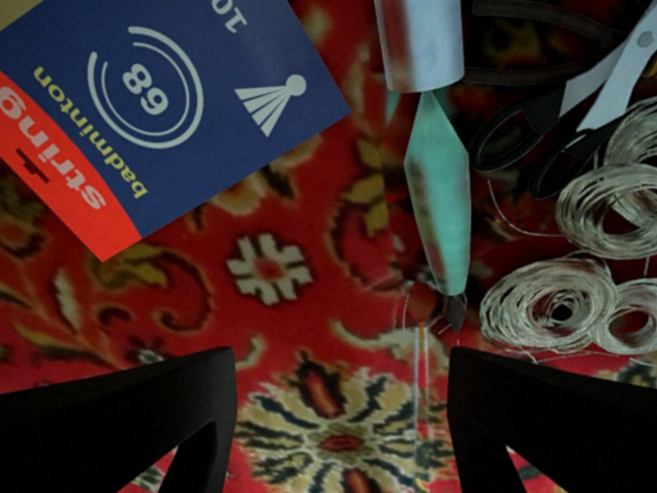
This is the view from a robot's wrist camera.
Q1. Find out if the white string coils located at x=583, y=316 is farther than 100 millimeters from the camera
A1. yes

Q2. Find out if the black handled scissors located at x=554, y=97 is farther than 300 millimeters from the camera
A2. no

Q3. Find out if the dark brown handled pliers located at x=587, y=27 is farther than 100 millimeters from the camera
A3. yes

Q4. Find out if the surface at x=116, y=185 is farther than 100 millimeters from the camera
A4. yes

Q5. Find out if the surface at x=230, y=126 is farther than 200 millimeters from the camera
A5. yes

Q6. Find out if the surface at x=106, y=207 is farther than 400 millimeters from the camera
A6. no

